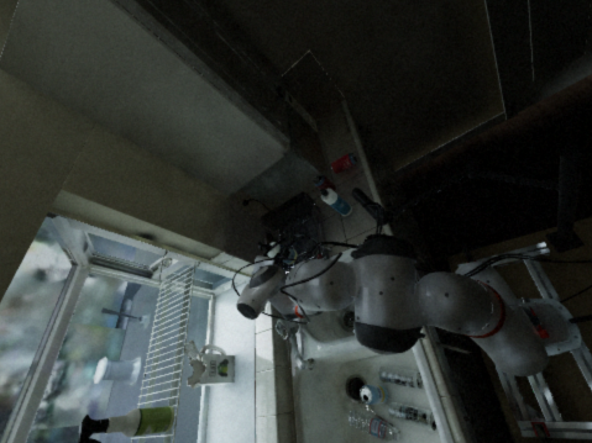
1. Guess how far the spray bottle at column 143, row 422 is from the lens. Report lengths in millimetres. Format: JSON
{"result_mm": 798}
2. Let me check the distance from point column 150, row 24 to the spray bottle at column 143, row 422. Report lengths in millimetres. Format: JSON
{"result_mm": 1163}
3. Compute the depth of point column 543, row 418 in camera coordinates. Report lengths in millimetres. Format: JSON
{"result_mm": 756}
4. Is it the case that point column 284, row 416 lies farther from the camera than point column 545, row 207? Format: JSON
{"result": false}
